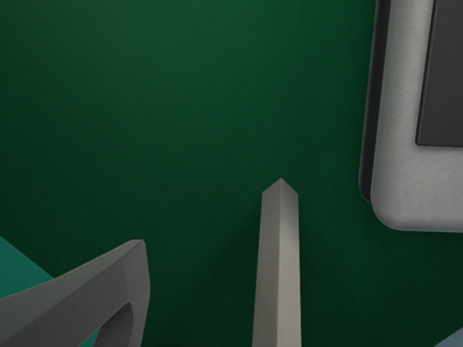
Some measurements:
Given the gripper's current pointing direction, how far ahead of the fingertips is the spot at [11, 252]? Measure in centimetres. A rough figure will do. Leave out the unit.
12
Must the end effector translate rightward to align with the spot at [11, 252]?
No
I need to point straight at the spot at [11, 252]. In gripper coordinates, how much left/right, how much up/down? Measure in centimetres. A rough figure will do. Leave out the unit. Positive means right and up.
-13, -8
